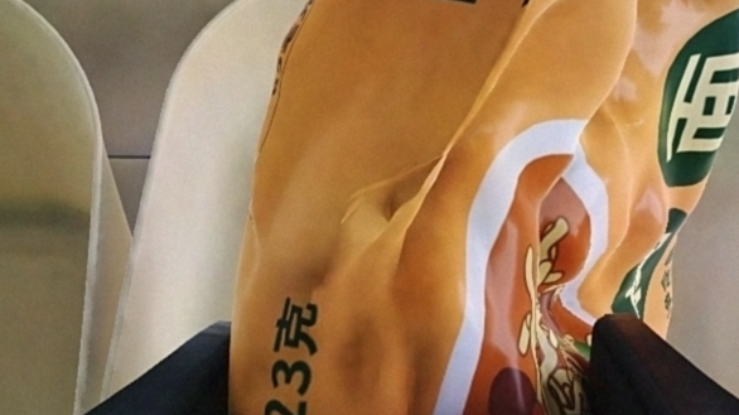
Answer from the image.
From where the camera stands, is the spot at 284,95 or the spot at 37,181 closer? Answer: spot at 284,95
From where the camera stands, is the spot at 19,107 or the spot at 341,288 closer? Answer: spot at 341,288
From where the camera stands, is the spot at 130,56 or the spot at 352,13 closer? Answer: spot at 352,13
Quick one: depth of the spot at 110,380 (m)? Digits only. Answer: 0.221
